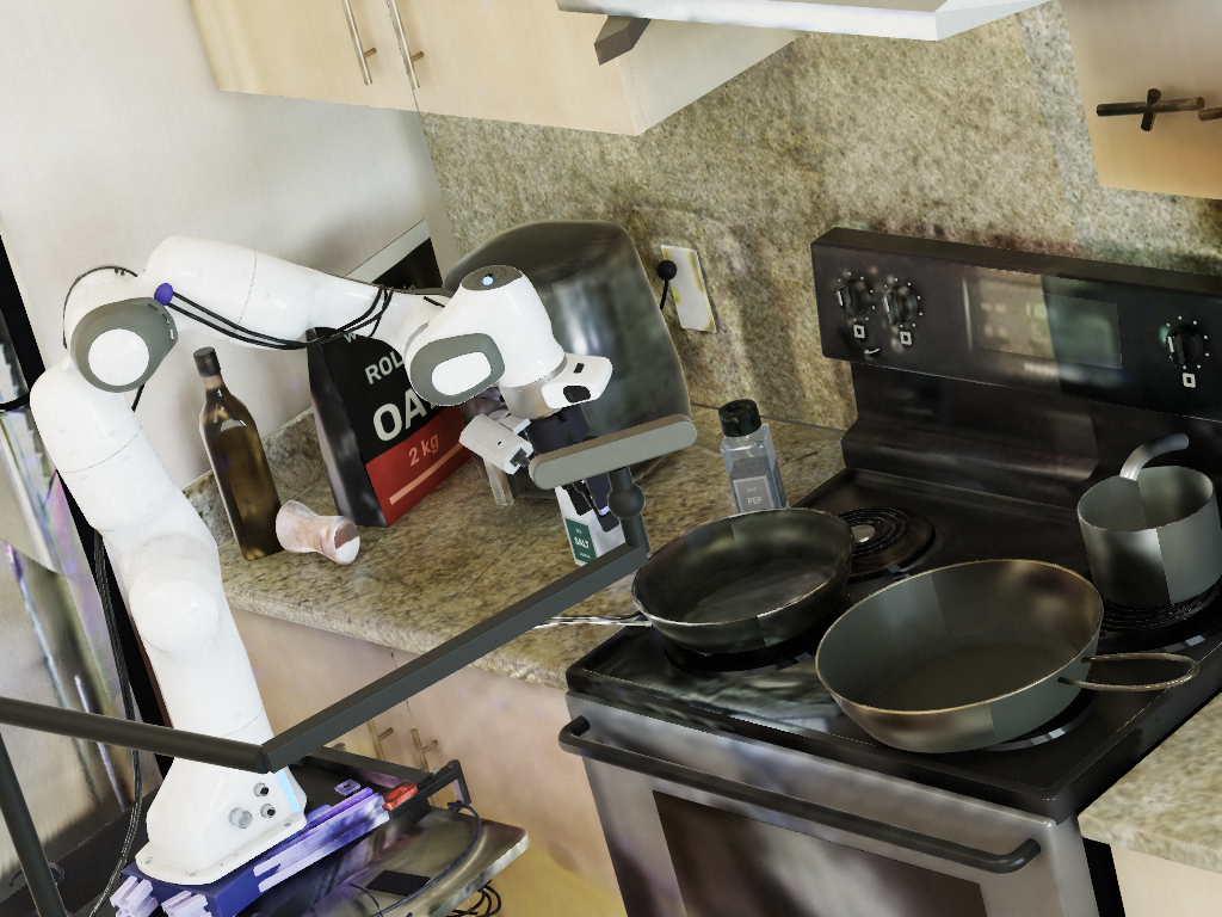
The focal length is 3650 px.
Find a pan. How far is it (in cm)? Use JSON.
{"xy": [1000, 665], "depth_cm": 416.4}
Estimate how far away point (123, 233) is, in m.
4.910
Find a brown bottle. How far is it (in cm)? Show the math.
Position in the image: (247, 494)
Opposite edges: (211, 376), (269, 554)
Size in the image = sqrt((269 - 211)**2 + (554 - 376)**2) = 187 px
Actual size ~ 26.7 cm
Distance from the camera = focal length * actual size / size in the image = 3650 * 26.7 / 187 = 521.1 cm
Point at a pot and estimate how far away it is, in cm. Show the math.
Position in the image: (1142, 521)
Opposite edges: (1134, 451), (1169, 603)
Size in the image = sqrt((1169 - 1134)**2 + (603 - 451)**2) = 156 px
Actual size ~ 19.1 cm
Distance from the camera = focal length * actual size / size in the image = 3650 * 19.1 / 156 = 446.9 cm
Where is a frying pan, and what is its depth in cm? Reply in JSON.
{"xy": [742, 557], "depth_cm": 452.8}
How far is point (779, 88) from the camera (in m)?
4.694
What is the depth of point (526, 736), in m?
4.670
